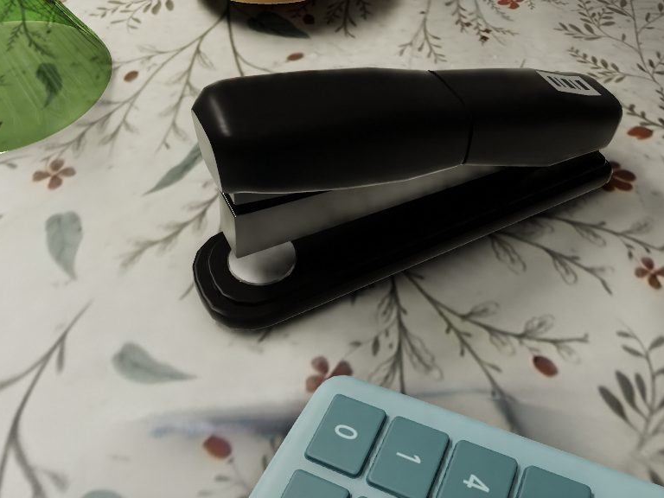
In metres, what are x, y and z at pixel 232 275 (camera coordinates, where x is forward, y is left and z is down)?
(0.197, 0.031, 0.008)

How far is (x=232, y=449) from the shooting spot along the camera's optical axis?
0.172 m

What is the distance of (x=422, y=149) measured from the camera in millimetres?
174

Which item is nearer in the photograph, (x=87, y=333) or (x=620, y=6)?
(x=87, y=333)

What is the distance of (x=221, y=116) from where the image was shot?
0.493ft

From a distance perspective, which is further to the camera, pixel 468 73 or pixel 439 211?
pixel 439 211

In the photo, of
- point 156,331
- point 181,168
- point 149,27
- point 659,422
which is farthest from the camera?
point 149,27

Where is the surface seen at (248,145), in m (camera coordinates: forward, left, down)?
(0.148, 0.019, -0.024)

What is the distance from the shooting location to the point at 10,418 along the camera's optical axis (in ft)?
0.589

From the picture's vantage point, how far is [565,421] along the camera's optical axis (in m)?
0.175

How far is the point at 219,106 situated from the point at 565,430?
127 millimetres

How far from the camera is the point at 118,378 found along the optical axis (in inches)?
7.35

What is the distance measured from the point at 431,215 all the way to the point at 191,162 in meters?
0.096

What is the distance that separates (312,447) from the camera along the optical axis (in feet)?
0.511

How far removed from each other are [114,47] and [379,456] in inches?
8.99

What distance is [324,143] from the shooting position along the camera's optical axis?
15.5cm

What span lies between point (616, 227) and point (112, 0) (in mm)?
258
